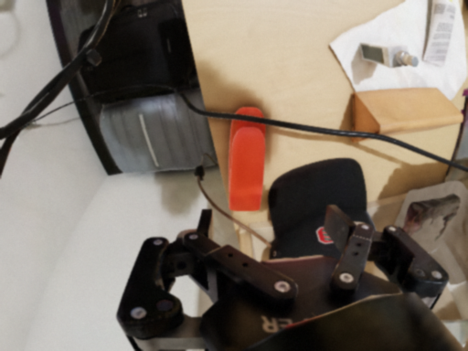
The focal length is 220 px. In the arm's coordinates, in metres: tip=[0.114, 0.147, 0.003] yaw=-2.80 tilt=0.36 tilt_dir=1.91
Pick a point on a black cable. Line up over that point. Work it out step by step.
Black cable: pixel (357, 134)
Spot straight below the gripper: (257, 159)
Gap right in the picture ≈ 0.099 m
Gap up in the picture ≈ 0.045 m
Picture right, in the arm's axes = (cos(yaw), sin(yaw)) = (cos(-2.80), sin(-2.80)) = (-0.942, -0.335)
Picture up, in the arm's axes = (-sin(yaw), cos(yaw)) = (0.335, -0.942)
Move = gap right × picture right + gap up × picture up = 0.099 × (-0.942, -0.335) + 0.045 × (0.335, -0.942) = (-0.078, -0.076) m
New position = tip + move = (0.114, 0.147) + (-0.078, -0.076) = (0.036, 0.071) m
Distance to move = √((-0.078)² + (-0.076)²) = 0.109 m
Already lined up (within 0.02 m)? 0.109 ≥ 0.02, so no
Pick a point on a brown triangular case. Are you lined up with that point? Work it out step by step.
Brown triangular case: pixel (398, 110)
Spot straight below the gripper: (257, 159)
Gap right in the picture ≈ 0.161 m
Gap up in the picture ≈ 0.074 m
Picture right, in the arm's axes = (cos(yaw), sin(yaw)) = (cos(-2.80), sin(-2.80)) = (-0.942, -0.335)
Picture up, in the arm's axes = (-sin(yaw), cos(yaw)) = (0.335, -0.942)
Move = gap right × picture right + gap up × picture up = 0.161 × (-0.942, -0.335) + 0.074 × (0.335, -0.942) = (-0.127, -0.124) m
New position = tip + move = (0.114, 0.147) + (-0.127, -0.124) = (-0.013, 0.023) m
Distance to move = √((-0.127)² + (-0.124)²) = 0.177 m
Lined up (within 0.02 m)? 0.177 ≥ 0.02, so no
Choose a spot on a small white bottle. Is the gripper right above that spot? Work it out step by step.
Small white bottle: pixel (376, 52)
Spot straight below the gripper: (257, 159)
Gap right in the picture ≈ 0.121 m
Gap up in the picture ≈ 0.131 m
Picture right, in the arm's axes = (cos(yaw), sin(yaw)) = (cos(-2.80), sin(-2.80)) = (-0.942, -0.335)
Picture up, in the arm's axes = (-sin(yaw), cos(yaw)) = (0.335, -0.942)
Move = gap right × picture right + gap up × picture up = 0.121 × (-0.942, -0.335) + 0.131 × (0.335, -0.942) = (-0.070, -0.164) m
New position = tip + move = (0.114, 0.147) + (-0.070, -0.164) = (0.044, -0.017) m
Distance to move = √((-0.070)² + (-0.164)²) = 0.178 m
Lined up (within 0.02 m)? 0.178 ≥ 0.02, so no
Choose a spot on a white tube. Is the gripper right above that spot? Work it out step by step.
White tube: pixel (439, 58)
Spot straight below the gripper: (257, 159)
Gap right in the picture ≈ 0.261 m
Gap up in the picture ≈ 0.159 m
Picture right, in the arm's axes = (cos(yaw), sin(yaw)) = (cos(-2.80), sin(-2.80)) = (-0.942, -0.335)
Picture up, in the arm's axes = (-sin(yaw), cos(yaw)) = (0.335, -0.942)
Move = gap right × picture right + gap up × picture up = 0.261 × (-0.942, -0.335) + 0.159 × (0.335, -0.942) = (-0.193, -0.237) m
New position = tip + move = (0.114, 0.147) + (-0.193, -0.237) = (-0.079, -0.090) m
Distance to move = √((-0.193)² + (-0.237)²) = 0.306 m
Lined up (within 0.02 m)? 0.306 ≥ 0.02, so no
